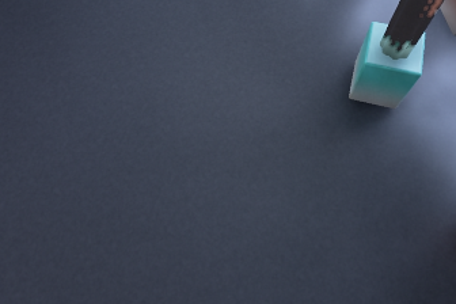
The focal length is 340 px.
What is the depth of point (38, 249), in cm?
16.6
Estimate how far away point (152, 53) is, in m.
0.213
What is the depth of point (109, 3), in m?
0.233
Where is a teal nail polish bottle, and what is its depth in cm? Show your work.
Position in the image: (376, 76)
Opposite edges: (357, 59), (421, 74)
Apparent size = √((421 − 357)² + (74 − 59)²) = 66 px
Actual size ≈ 3.4 cm
Depth = focal length × actual size ÷ apparent size = 340 × 3.4 ÷ 66 = 17.5 cm
